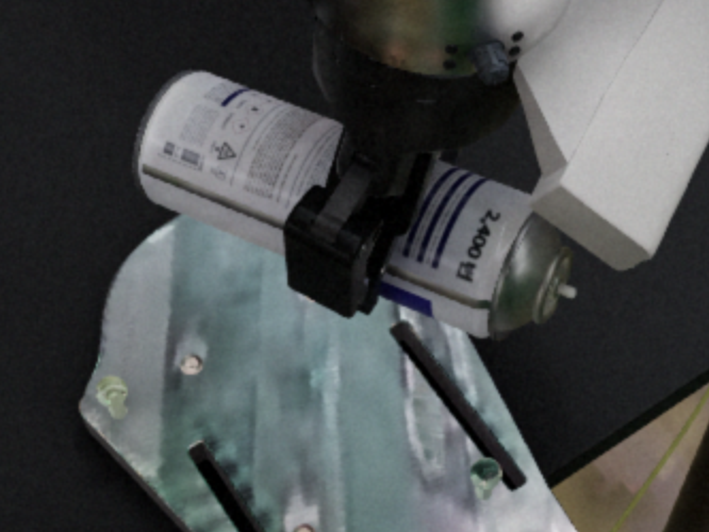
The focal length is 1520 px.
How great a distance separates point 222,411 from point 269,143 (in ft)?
0.522

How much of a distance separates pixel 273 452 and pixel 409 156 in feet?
0.740

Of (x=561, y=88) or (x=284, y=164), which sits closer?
(x=561, y=88)

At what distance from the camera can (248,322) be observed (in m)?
0.738

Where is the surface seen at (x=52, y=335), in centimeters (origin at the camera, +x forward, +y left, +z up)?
(76.2, 15.0, -3.4)

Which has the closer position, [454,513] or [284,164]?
[284,164]

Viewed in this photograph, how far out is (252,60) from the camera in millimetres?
844

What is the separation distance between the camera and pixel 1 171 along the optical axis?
0.811 meters

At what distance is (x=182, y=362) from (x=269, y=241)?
5.08 inches

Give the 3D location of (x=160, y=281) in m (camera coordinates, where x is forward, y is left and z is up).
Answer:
(0.750, 0.095, -0.008)

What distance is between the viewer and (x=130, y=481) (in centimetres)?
72.2

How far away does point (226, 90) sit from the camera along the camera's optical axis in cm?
63.1

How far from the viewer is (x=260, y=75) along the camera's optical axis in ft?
2.751

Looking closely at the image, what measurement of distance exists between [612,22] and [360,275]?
5.13 inches

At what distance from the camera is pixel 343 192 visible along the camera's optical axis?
517 millimetres

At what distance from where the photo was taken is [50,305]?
770mm

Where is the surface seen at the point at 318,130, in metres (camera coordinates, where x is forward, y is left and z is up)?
(0.613, 0.015, 0.055)

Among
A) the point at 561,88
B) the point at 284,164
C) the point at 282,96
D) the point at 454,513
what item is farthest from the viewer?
the point at 282,96

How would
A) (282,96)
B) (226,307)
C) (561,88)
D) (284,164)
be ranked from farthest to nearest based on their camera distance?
(282,96) → (226,307) → (284,164) → (561,88)

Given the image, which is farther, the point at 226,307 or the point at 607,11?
the point at 226,307

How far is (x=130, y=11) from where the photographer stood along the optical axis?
0.864 meters

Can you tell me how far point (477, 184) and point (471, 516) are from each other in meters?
0.171

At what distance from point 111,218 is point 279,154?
212 millimetres
